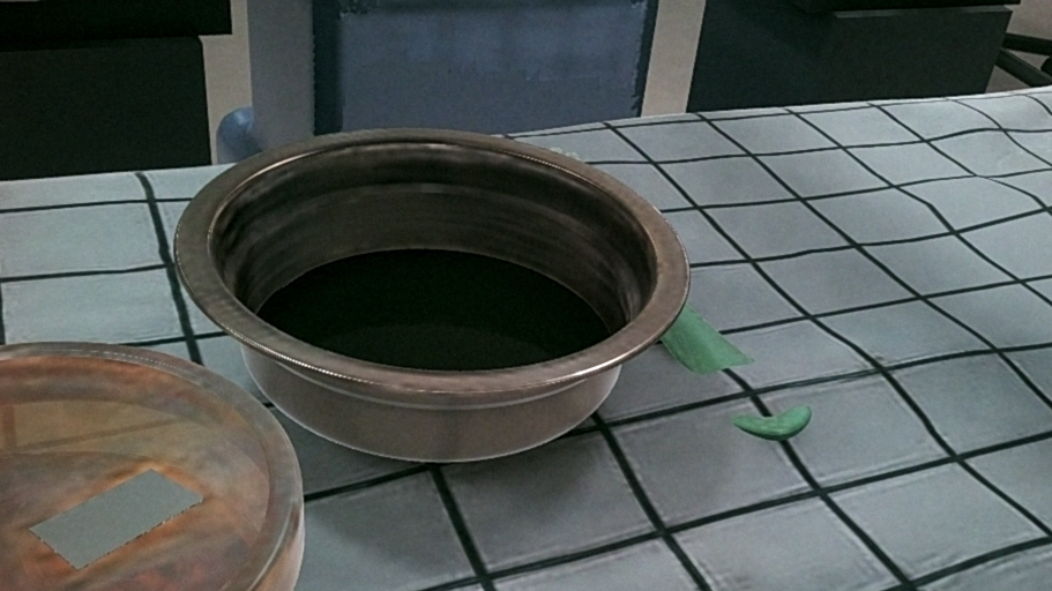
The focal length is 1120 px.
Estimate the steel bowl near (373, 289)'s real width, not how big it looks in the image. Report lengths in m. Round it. 0.12
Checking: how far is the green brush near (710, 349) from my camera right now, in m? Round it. 0.34
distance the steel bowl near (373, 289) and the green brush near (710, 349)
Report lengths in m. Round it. 0.10
